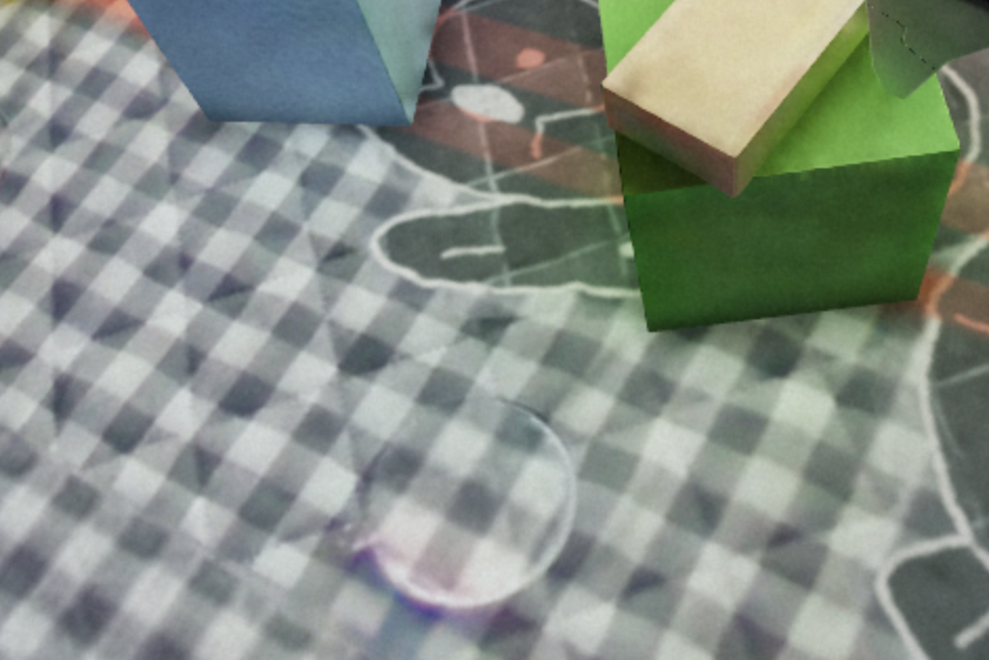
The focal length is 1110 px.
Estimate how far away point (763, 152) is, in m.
0.199
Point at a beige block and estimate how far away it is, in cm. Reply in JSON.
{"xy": [731, 40], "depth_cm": 20.2}
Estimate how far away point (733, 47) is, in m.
0.201
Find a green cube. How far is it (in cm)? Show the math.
Location: (866, 225)
Edge pixels: (626, 210), (959, 154)
Size in the image = √((959 − 626)² + (210 − 154)²) = 338 px
Real size ≈ 6.0 cm
Depth = focal length × real size / size in the image = 1110 × 6.0 / 338 = 19.7 cm
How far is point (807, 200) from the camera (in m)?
0.208
